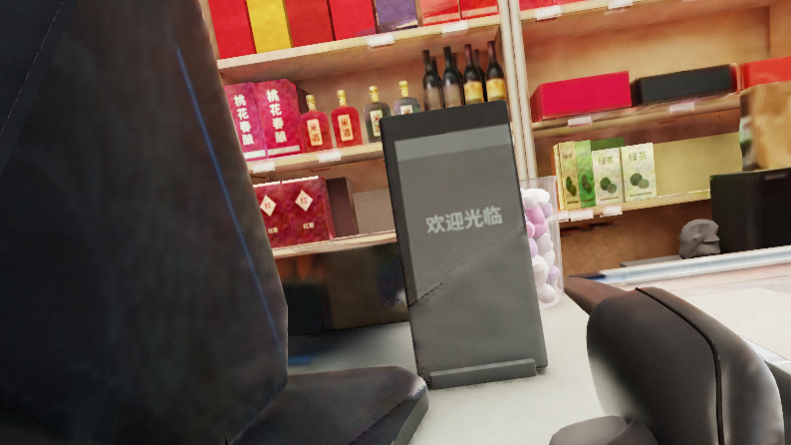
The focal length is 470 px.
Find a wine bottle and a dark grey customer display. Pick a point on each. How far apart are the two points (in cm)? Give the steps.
Wine bottle: pixel (472, 75), depth ≈ 172.5 cm
Dark grey customer display: pixel (471, 219), depth ≈ 29.2 cm
Gap in the image plane ≈ 71.1 cm
Depth gap = 172.5 − 29.2 = 143.3 cm
Total distance = √(gap in the image plane² + depth gap²) = √(71.1² + 143.3²) = 160.0 cm
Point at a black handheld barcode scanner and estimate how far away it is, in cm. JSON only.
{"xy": [691, 430], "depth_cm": 12.0}
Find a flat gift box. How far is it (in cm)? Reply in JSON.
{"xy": [676, 88], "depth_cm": 165.4}
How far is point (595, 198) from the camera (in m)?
1.79
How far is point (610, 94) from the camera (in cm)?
166.3
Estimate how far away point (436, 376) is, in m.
0.29
